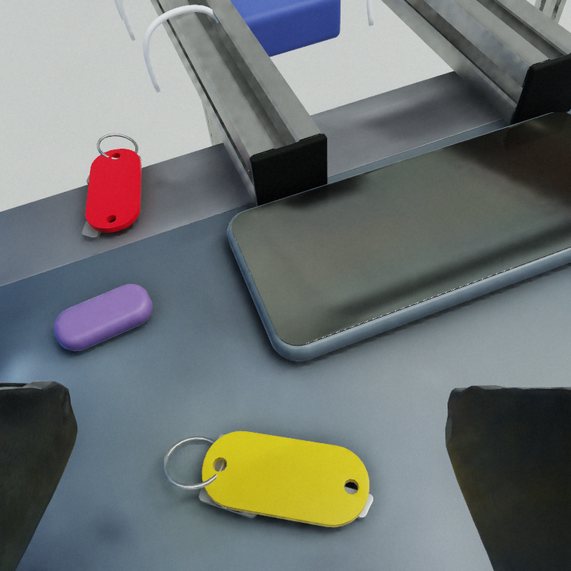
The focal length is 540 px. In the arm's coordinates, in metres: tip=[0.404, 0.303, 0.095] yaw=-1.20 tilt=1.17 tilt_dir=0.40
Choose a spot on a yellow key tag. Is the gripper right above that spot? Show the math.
Yellow key tag: at (271, 473)
Where the gripper would land: (282, 475)
Error right in the image ~ -0.003 m
Error up in the image ~ 0.000 m
Image right, in the arm's axes = (cos(yaw), sin(yaw)) = (cos(-1.20), sin(-1.20)) = (0.362, -0.932)
Image up, in the arm's axes = (-sin(yaw), cos(yaw)) = (0.932, 0.362)
Move = error right * image right + error up * image up = -0.003 * (0.362, -0.932) + 0.000 * (0.932, 0.362) = (-0.001, 0.003) m
Target = tip + move = (0.404, 0.303) + (-0.001, 0.003) = (0.403, 0.306) m
Length of the move = sqrt((-0.001)**2 + 0.003**2) = 0.003 m
Lined up (within 0.02 m)? 0.003 < 0.02, so yes
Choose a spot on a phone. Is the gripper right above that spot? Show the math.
Phone: at (440, 232)
Where the gripper would land: (282, 475)
Error right in the image ~ 0.057 m
Error up in the image ~ 0.084 m
Image right, in the arm's axes = (cos(yaw), sin(yaw)) = (cos(-1.20), sin(-1.20)) = (0.362, -0.932)
Image up, in the arm's axes = (-sin(yaw), cos(yaw)) = (0.932, 0.362)
Move = error right * image right + error up * image up = 0.057 * (0.362, -0.932) + 0.084 * (0.932, 0.362) = (0.099, -0.023) m
Target = tip + move = (0.404, 0.303) + (0.099, -0.023) = (0.503, 0.280) m
Length of the move = sqrt(0.099**2 + (-0.023)**2) = 0.102 m
Lined up (within 0.02 m)? 0.102 >= 0.02, so no
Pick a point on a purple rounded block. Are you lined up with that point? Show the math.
Purple rounded block: at (88, 325)
Where the gripper would land: (282, 475)
Error right in the image ~ -0.066 m
Error up in the image ~ 0.050 m
Image right, in the arm's axes = (cos(yaw), sin(yaw)) = (cos(-1.20), sin(-1.20)) = (0.362, -0.932)
Image up, in the arm's axes = (-sin(yaw), cos(yaw)) = (0.932, 0.362)
Move = error right * image right + error up * image up = -0.066 * (0.362, -0.932) + 0.050 * (0.932, 0.362) = (0.023, 0.080) m
Target = tip + move = (0.404, 0.303) + (0.023, 0.080) = (0.427, 0.383) m
Length of the move = sqrt(0.023**2 + 0.080**2) = 0.083 m
Lined up (within 0.02 m)? 0.083 >= 0.02, so no
